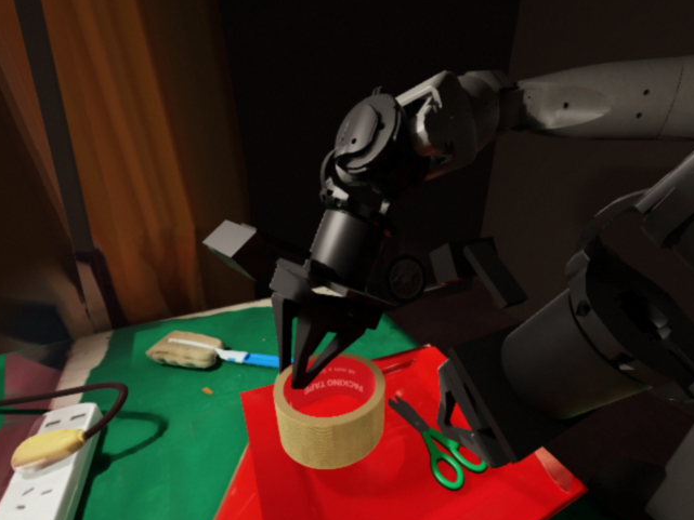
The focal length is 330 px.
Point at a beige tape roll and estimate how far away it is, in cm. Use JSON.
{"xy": [349, 432], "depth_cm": 24.1}
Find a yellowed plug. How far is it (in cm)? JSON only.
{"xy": [25, 458], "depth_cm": 26.7}
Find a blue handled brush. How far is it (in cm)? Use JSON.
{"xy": [178, 350], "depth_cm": 43.1}
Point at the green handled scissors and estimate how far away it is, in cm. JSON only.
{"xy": [448, 444], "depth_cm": 30.9}
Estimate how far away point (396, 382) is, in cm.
39.8
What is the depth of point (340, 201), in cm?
25.0
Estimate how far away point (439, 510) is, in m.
0.265
